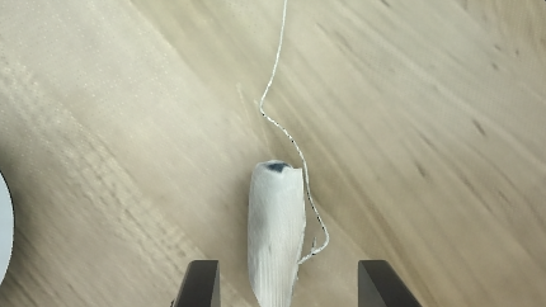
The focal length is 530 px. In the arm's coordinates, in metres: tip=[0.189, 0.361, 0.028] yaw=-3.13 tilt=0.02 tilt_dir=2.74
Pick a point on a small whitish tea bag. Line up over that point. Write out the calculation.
Small whitish tea bag: pixel (266, 240)
Where the gripper would land: (284, 284)
Gap right in the picture ≈ -0.004 m
Gap up in the picture ≈ 0.005 m
Picture right, in the arm's axes = (cos(yaw), sin(yaw)) = (cos(-3.13), sin(-3.13)) = (-1.000, -0.012)
Picture up, in the arm's axes = (-sin(yaw), cos(yaw)) = (0.012, -1.000)
Move = gap right * picture right + gap up * picture up = -0.004 * (-1.000, -0.012) + 0.005 * (0.012, -1.000) = (0.004, -0.005) m
Target = tip + move = (0.189, 0.361) + (0.004, -0.005) = (0.193, 0.356) m
Distance to move = sqrt(0.004^2 + (-0.005)^2) = 0.006 m
Lined up before the move (within 0.02 m)? 0.006 < 0.02, so yes
